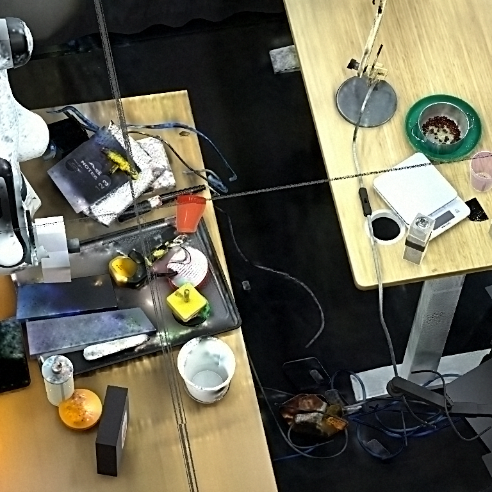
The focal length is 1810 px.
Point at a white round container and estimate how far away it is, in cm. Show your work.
Pixel: (202, 372)
Opposite edges: (193, 338), (222, 396)
Apparent size = √((222 - 193)² + (396 - 338)²) = 65 px
Actual size ≈ 14.5 cm
Distance = focal length × actual size / apparent size = 1810 × 14.5 / 65 = 403.8 cm
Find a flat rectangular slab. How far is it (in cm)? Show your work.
Pixel: (48, 336)
Opposite edges: (28, 340), (152, 324)
Apparent size = √((152 - 28)² + (340 - 324)²) = 125 px
Actual size ≈ 28.3 cm
Distance = focal length × actual size / apparent size = 1810 × 28.3 / 125 = 409.8 cm
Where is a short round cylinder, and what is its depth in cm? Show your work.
Pixel: (184, 262)
Opposite edges: (173, 288), (201, 252)
Apparent size = √((201 - 173)² + (288 - 252)²) = 46 px
Actual size ≈ 11.0 cm
Distance = focal length × actual size / apparent size = 1810 × 11.0 / 46 = 432.8 cm
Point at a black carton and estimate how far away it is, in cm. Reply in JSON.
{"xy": [116, 407], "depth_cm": 388.4}
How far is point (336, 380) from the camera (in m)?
4.874
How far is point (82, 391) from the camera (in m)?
4.035
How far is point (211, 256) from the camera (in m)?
4.232
